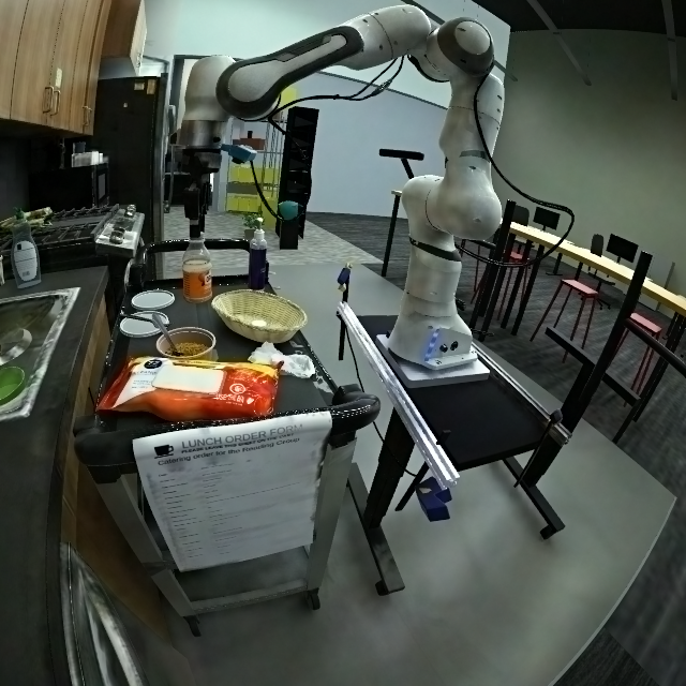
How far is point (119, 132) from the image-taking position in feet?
5.71

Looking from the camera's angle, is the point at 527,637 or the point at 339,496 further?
the point at 527,637

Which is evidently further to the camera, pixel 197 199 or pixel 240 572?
pixel 240 572

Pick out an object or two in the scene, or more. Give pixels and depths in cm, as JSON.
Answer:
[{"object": "plastic tub", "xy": [192, 336], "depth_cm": 68.5}, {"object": "paper sheet", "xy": [253, 478], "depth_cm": 39.2}, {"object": "dishwasher door", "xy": [119, 636], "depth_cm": 23.7}]

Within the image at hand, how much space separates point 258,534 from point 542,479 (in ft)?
5.35

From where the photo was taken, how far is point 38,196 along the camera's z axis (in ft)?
4.18

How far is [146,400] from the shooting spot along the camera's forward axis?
0.48m

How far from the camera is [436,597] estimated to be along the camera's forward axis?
3.258 ft

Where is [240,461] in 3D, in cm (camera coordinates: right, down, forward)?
(-11.4, 13.2, 37.2)

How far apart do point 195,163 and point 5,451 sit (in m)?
0.56

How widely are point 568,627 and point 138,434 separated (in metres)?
1.51

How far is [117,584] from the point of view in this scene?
1.564ft

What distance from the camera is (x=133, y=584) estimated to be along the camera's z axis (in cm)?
58.3

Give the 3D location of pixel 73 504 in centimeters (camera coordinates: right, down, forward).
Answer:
(-42.4, 25.4, 40.8)

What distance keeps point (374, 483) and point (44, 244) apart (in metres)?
1.32

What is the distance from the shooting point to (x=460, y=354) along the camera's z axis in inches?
31.31

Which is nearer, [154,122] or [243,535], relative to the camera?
[243,535]

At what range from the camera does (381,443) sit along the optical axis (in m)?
1.68
